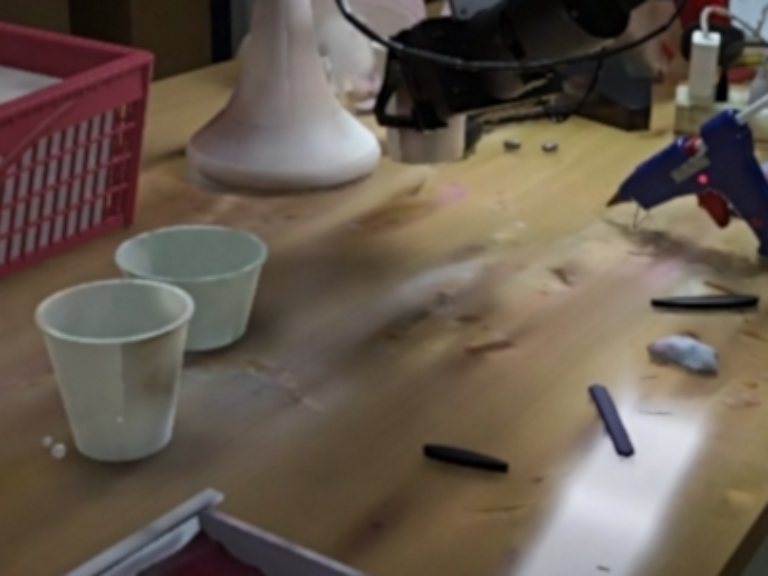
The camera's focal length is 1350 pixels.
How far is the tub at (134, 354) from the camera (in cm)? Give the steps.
True span: about 9.1 cm
Edge pixels: (104, 281), (159, 449)
Span in pixels = sqrt((159 - 104)^2 + (449 - 281)^2) = 177 px
Depth = focal length * true span / span in pixels = 1350 * 9.1 / 177 = 69.4 cm
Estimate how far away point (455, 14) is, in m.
0.86
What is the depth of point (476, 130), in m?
1.16
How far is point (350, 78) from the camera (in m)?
1.25
